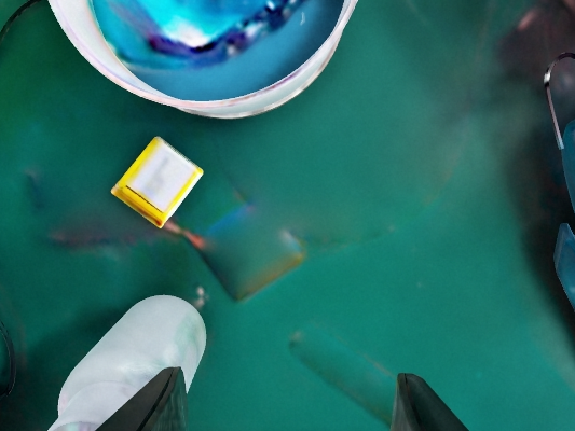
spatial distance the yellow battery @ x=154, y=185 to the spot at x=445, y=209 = 11.1 centimetres
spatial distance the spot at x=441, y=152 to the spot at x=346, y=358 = 8.9 centimetres
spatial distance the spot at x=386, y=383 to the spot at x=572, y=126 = 11.9 centimetres
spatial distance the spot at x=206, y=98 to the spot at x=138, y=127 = 4.7 centimetres
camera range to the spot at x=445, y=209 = 21.9 centimetres
